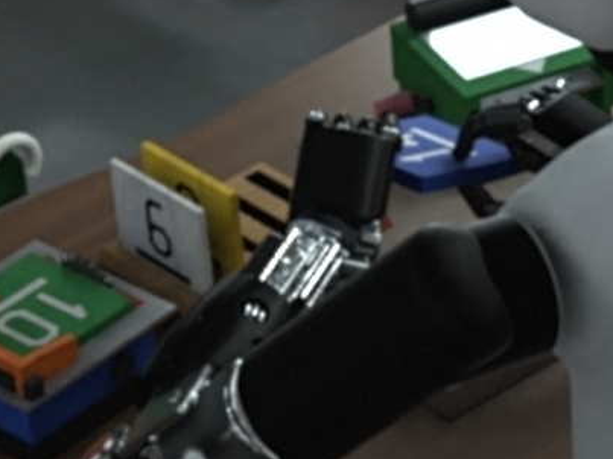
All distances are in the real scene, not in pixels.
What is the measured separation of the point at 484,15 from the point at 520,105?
38.0cm

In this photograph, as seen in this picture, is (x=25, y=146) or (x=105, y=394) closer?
(x=105, y=394)

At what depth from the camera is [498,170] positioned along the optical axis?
6.997 ft

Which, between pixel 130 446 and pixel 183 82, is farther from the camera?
pixel 183 82

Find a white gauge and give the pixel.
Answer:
(154, 224)

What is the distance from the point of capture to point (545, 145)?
2079mm

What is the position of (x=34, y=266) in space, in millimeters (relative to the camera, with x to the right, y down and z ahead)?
(-211, 29, 2178)

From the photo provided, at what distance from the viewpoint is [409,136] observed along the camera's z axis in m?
2.17

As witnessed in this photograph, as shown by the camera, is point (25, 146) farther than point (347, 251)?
Yes

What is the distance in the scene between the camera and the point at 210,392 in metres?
1.73

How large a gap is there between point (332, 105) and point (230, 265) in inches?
12.99

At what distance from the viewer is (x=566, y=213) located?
5.496ft

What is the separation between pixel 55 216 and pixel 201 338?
52.8 centimetres

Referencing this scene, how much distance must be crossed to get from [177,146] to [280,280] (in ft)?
1.77

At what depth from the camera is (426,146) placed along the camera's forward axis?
7.051 feet

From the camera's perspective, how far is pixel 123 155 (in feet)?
12.76

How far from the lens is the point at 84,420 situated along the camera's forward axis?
83.61 inches

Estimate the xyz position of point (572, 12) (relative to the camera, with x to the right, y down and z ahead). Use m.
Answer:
(0.163, -0.133, 1.716)
